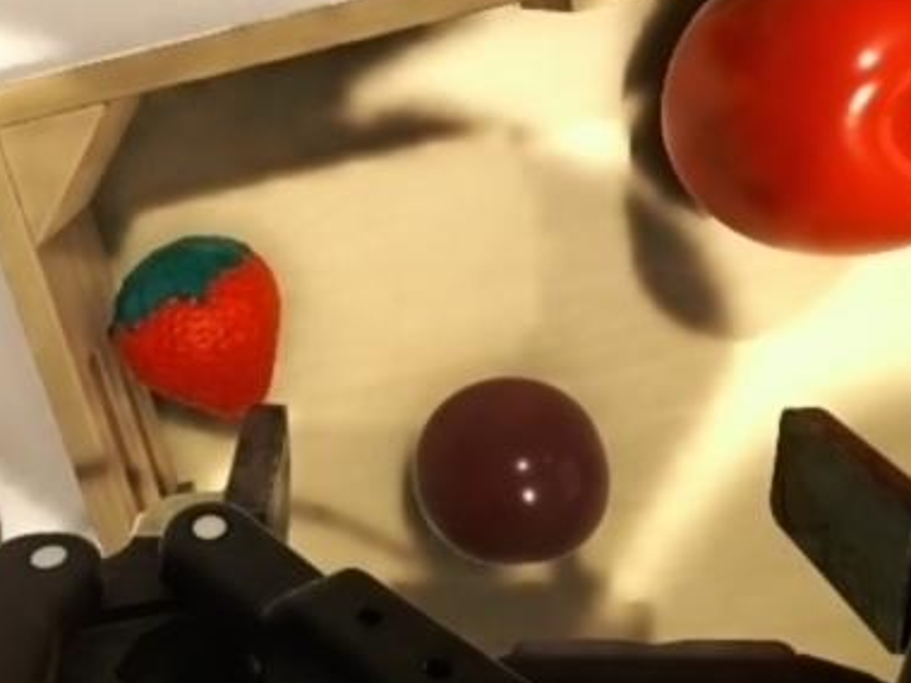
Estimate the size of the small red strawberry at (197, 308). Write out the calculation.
Physical span ≈ 4.4 cm
Endpoints: (182, 402), (210, 235)
Apparent span = √((210 − 182)² + (402 − 235)²) = 169 px
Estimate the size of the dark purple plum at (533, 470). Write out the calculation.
Physical span ≈ 5.3 cm
Endpoints: (412, 470), (611, 470)
Apparent span = 611 − 412 = 199 px
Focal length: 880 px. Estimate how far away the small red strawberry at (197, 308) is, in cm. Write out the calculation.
Distance = focal length × physical span / apparent span = 880 × 4.4 / 169 = 22.9 cm
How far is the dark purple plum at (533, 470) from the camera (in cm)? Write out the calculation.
Distance = focal length × physical span / apparent span = 880 × 5.3 / 199 = 23.4 cm
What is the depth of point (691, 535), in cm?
27.9
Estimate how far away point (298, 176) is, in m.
0.25
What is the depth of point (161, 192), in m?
0.25
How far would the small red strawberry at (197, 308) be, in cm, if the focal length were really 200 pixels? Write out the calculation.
Distance = focal length × physical span / apparent span = 200 × 4.4 / 169 = 5.2 cm
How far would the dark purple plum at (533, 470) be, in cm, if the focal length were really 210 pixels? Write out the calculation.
Distance = focal length × physical span / apparent span = 210 × 5.3 / 199 = 5.6 cm
